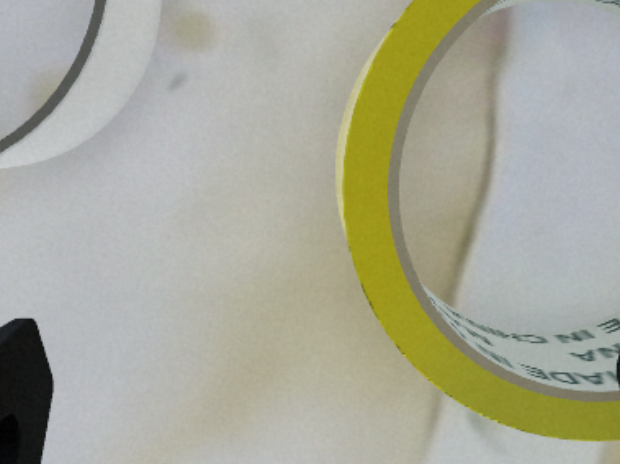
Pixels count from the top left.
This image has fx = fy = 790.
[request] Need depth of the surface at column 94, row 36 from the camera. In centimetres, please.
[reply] Approx. 13.9 cm
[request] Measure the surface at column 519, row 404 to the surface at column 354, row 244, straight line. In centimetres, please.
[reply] Approx. 4.3 cm
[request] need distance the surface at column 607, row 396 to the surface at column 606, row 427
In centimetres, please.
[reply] Approx. 0.6 cm
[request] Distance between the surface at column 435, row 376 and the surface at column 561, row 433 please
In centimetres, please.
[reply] Approx. 2.6 cm
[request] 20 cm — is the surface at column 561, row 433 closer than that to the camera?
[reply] Yes
